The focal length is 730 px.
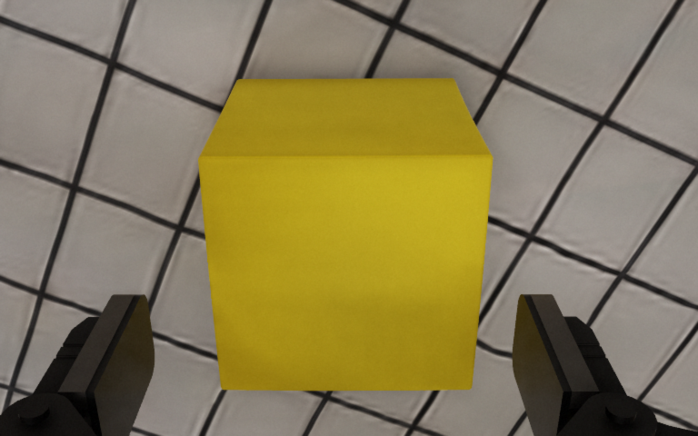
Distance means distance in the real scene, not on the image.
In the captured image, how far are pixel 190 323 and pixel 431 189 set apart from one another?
0.136 meters

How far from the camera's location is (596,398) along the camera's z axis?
5.10 inches

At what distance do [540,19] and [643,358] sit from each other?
140 millimetres

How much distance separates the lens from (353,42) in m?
0.230

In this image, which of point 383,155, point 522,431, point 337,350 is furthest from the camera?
point 522,431

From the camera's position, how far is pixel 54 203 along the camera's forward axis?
0.256m

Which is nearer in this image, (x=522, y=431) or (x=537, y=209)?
(x=537, y=209)

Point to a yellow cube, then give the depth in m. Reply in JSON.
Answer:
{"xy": [294, 167], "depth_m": 0.174}

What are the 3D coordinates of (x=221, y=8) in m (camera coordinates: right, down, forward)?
(-0.039, -0.065, 0.225)

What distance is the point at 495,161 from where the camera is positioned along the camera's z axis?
24.9 centimetres

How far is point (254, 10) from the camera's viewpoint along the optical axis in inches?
8.85

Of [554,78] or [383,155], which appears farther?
[554,78]

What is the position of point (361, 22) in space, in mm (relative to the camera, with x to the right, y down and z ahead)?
(4, -61, 228)

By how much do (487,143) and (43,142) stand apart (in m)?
0.150

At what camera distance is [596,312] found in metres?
0.273

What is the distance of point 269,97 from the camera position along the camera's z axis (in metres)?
0.215

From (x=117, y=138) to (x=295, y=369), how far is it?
0.103m

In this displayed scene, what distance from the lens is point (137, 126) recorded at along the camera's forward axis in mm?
244
